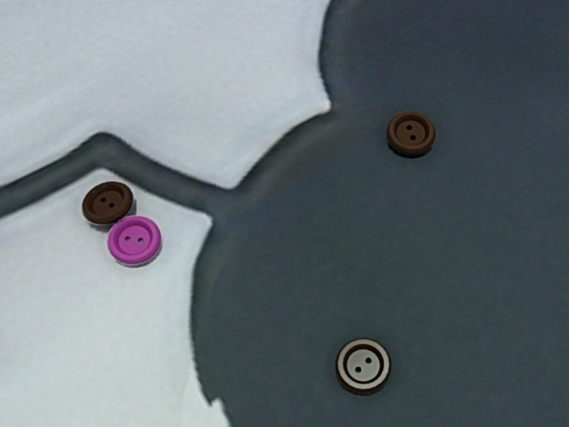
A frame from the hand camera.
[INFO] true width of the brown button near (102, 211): 11 mm
